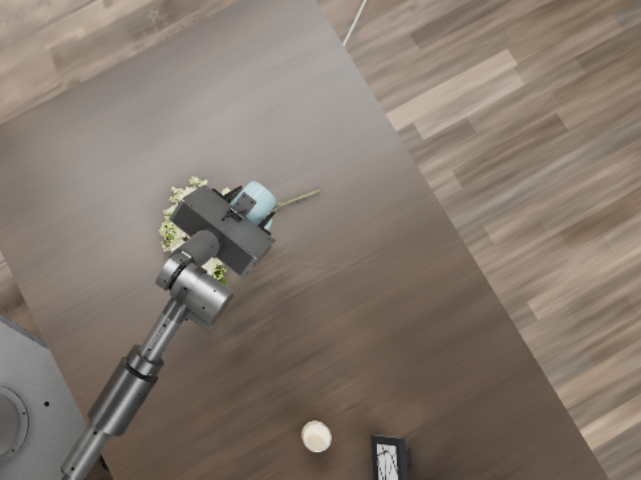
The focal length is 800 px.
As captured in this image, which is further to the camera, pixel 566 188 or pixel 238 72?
pixel 566 188

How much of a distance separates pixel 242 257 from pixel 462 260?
21.67 inches

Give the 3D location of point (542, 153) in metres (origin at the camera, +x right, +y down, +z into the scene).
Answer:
(0.656, -0.259, 2.423)

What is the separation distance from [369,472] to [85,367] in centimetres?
57.3

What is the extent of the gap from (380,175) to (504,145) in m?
0.924

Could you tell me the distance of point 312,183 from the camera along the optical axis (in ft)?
5.271

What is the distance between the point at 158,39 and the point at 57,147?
937 mm

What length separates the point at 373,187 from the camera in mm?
1612

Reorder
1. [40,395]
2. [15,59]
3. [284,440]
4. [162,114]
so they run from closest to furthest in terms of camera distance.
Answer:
[284,440], [162,114], [40,395], [15,59]

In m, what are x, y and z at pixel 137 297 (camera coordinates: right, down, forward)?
(-0.357, 0.113, 1.548)

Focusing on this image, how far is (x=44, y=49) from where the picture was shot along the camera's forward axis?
2.397 meters

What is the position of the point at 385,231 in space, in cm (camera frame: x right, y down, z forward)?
(12.8, -1.7, 159.8)

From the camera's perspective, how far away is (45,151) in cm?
158.8

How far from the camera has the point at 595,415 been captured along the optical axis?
2298mm

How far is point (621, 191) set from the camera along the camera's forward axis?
7.925ft

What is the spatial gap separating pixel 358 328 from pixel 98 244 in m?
0.536

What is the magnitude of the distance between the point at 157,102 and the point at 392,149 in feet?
1.599

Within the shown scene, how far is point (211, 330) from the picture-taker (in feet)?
5.070

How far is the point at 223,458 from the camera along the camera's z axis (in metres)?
1.506

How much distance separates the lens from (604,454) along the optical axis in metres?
2.281

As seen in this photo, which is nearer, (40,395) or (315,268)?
(315,268)

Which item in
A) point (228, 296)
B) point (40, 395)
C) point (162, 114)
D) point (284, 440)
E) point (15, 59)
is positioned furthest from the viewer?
point (15, 59)
